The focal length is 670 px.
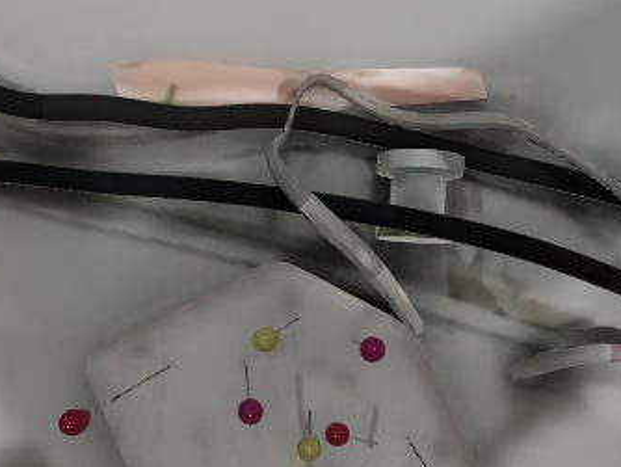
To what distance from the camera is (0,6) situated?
0.604 feet

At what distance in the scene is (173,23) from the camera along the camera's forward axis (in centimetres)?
18.5

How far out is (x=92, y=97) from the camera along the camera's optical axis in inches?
6.56

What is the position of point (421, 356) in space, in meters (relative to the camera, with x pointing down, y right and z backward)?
(0.031, 0.027, -0.163)

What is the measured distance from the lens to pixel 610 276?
0.523 feet

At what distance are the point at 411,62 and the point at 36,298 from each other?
0.394ft

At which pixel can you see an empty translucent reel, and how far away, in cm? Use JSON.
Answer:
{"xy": [408, 186], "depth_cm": 17.0}

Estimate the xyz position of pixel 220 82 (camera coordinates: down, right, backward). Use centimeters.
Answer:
(-3.8, -2.4, -18.3)

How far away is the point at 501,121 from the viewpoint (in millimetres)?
176

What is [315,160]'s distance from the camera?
0.609 ft

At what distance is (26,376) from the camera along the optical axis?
0.181 m

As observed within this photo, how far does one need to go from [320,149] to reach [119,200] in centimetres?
5.6

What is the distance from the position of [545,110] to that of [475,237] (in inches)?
1.99

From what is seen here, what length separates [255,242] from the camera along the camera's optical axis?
0.605ft
